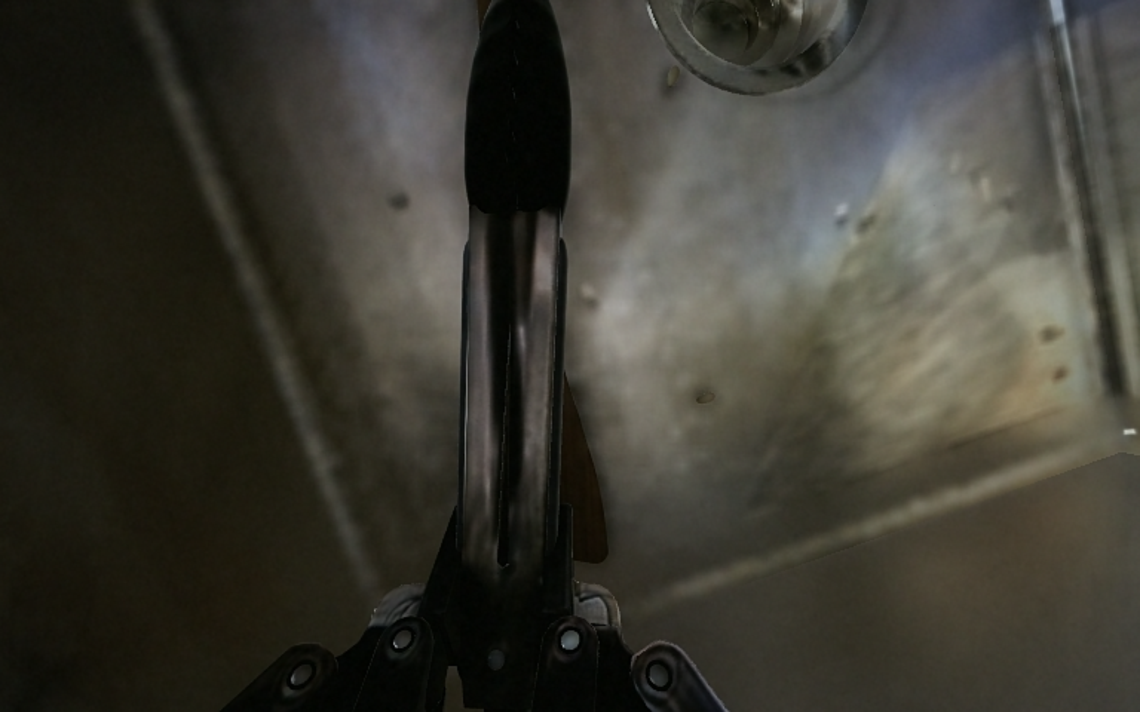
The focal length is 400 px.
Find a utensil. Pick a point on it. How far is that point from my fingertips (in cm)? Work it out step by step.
Where the fingertips would meet: at (515, 522), depth: about 13.2 cm
Utensil: at (520, 239), depth: about 12.3 cm
Ahead = object depth - fingertip depth = 12.3 - 13.2 = -0.9 cm
Right of the fingertips: about 0.3 cm
Down from the fingertips: about -9.0 cm
Distance = sqrt(ahead^2 + right^2 + down^2) = sqrt((-0.9)^2 + 0.3^2 + (-9.0)^2) = 9.0 cm
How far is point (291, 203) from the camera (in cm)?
18.6
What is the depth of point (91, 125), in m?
0.137
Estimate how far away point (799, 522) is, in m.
0.217
